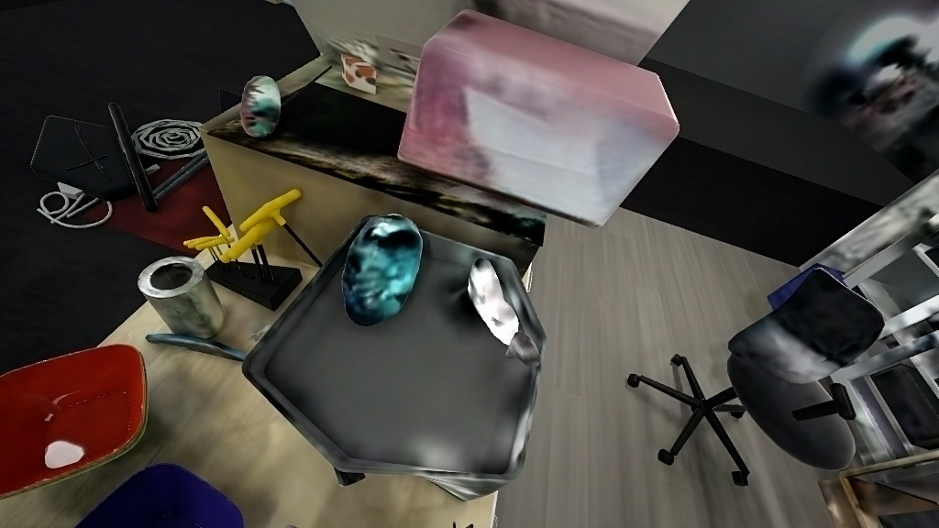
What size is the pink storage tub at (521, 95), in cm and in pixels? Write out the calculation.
Physical size ≈ 42.1 cm
Edges: (415, 79), (656, 161)
Size in the image = √((656 − 415)² + (161 − 79)²) = 255 px
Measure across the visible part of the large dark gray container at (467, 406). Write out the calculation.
Physical size ≈ 38.7 cm
Edges: (273, 323), (534, 406)
Size in the image = √((534 − 273)² + (406 − 323)²) = 274 px
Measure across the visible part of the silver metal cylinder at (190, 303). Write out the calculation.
Physical size ≈ 18.1 cm
Edges: (157, 260), (214, 334)
Size in the image = √((214 − 157)² + (334 − 260)²) = 93 px
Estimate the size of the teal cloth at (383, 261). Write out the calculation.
Physical size ≈ 19.0 cm
Edges: (366, 326), (396, 213)
Size in the image = √((396 − 366)² + (326 − 213)²) = 117 px
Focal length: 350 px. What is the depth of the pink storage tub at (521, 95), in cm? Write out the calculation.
Distance = focal length × physical size ÷ size in the image = 350 × 42.1 ÷ 255 = 57.8 cm
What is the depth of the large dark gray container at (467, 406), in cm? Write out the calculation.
Distance = focal length × physical size ÷ size in the image = 350 × 38.7 ÷ 274 = 49.4 cm
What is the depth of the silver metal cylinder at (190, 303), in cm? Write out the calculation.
Distance = focal length × physical size ÷ size in the image = 350 × 18.1 ÷ 93 = 68.1 cm
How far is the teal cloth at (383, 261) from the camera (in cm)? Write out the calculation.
Distance = focal length × physical size ÷ size in the image = 350 × 19.0 ÷ 117 = 56.8 cm
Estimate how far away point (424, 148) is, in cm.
67.4
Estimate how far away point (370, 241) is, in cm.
54.3
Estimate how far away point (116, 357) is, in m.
0.62
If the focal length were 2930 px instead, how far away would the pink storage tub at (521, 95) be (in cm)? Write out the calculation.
Distance = focal length × physical size ÷ size in the image = 2930 × 42.1 ÷ 255 = 483.7 cm
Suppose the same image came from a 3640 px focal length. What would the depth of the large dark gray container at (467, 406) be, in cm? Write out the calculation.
Distance = focal length × physical size ÷ size in the image = 3640 × 38.7 ÷ 274 = 514.1 cm
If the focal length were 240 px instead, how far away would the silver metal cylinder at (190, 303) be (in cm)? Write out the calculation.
Distance = focal length × physical size ÷ size in the image = 240 × 18.1 ÷ 93 = 46.7 cm
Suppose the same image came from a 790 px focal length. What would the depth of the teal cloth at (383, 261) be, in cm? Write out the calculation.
Distance = focal length × physical size ÷ size in the image = 790 × 19.0 ÷ 117 = 128.3 cm
